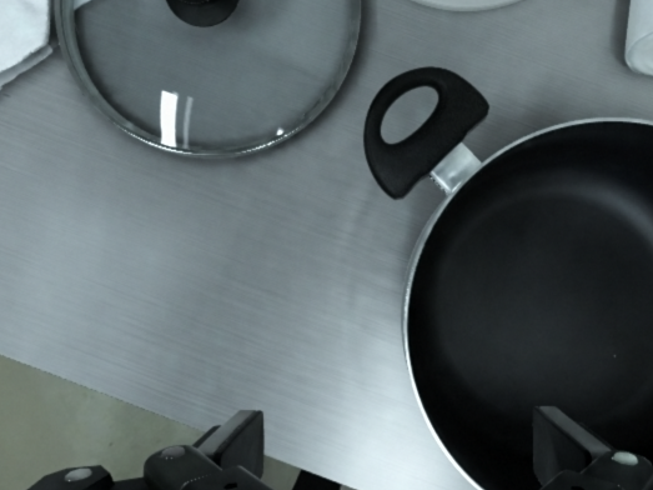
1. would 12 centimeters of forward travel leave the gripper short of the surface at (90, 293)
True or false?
True
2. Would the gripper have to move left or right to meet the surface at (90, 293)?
Confirmed: left.
